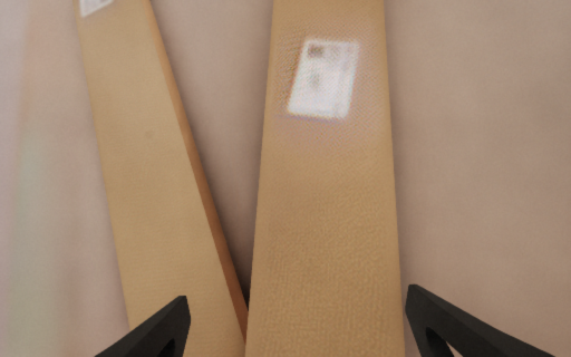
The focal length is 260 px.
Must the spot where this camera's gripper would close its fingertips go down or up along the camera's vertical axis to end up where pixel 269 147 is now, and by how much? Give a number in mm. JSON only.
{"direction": "up", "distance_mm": 71}

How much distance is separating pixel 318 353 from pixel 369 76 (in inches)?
6.51

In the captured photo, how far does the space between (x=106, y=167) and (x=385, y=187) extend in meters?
0.218

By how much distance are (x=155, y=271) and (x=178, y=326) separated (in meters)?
0.100

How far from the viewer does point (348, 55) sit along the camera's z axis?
175 mm

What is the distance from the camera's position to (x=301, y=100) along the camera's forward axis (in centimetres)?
17.2

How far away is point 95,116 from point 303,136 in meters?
0.197

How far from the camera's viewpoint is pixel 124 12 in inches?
10.03

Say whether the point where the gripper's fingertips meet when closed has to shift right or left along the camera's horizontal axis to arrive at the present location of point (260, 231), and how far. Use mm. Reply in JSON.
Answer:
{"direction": "left", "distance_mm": 20}

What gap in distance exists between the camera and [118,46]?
0.245 metres

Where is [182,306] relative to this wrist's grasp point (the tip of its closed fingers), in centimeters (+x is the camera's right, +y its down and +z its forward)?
(-4.4, -0.1, -0.5)

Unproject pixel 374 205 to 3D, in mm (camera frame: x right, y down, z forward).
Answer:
(51, 16, 146)

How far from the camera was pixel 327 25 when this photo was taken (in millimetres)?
185

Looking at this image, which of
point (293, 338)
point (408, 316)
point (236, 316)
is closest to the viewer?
point (408, 316)

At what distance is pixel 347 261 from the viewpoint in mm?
140

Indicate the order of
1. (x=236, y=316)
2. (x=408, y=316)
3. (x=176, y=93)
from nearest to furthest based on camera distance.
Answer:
(x=408, y=316)
(x=236, y=316)
(x=176, y=93)

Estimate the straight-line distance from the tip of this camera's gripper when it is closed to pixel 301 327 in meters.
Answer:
0.043

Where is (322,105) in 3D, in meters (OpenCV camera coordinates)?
(0.025, -0.048, 0.168)

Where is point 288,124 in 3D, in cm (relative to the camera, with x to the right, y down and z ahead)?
(0.2, -3.6, 16.9)

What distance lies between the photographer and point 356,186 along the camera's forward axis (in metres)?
0.150

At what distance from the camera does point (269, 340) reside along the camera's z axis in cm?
13.7

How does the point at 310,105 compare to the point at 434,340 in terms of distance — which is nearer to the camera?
the point at 434,340

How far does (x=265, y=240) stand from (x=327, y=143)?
0.232 feet

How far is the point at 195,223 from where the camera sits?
0.597ft

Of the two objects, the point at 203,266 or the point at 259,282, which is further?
the point at 203,266

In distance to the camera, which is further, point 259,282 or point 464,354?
point 259,282

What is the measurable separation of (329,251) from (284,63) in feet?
0.433
